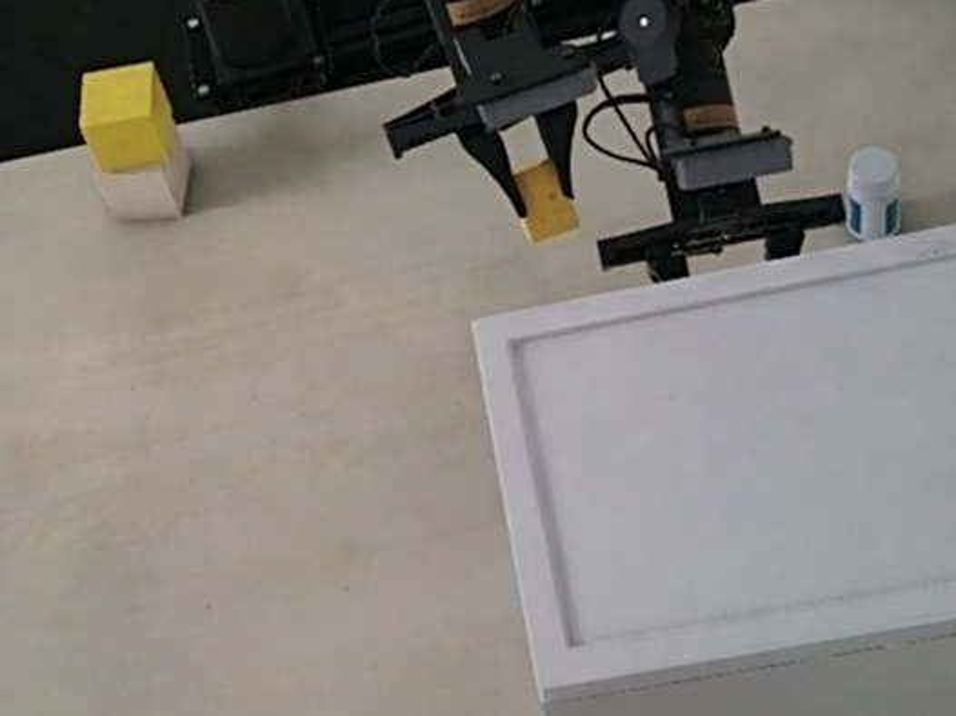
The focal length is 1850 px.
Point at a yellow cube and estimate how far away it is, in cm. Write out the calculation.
Position in the image: (108, 117)
Endpoints: (117, 69), (133, 167)
Size in pixels = √((133 − 117)² + (167 − 69)²) = 99 px
Actual size ≈ 8.2 cm
Depth = focal length × actual size / size in pixels = 1850 × 8.2 / 99 = 153.2 cm
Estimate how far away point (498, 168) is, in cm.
119.8
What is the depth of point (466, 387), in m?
1.40
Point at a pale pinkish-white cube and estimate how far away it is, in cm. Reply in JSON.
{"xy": [168, 189], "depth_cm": 155.4}
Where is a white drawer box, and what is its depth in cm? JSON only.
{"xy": [769, 442], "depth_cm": 105.4}
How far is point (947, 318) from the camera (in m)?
1.08
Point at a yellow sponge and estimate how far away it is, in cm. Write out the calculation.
Position in the image: (555, 213)
Endpoints: (530, 161), (554, 236)
Size in pixels = √((554 − 530)² + (236 − 161)²) = 79 px
Actual size ≈ 5.3 cm
Depth = focal length × actual size / size in pixels = 1850 × 5.3 / 79 = 124.1 cm
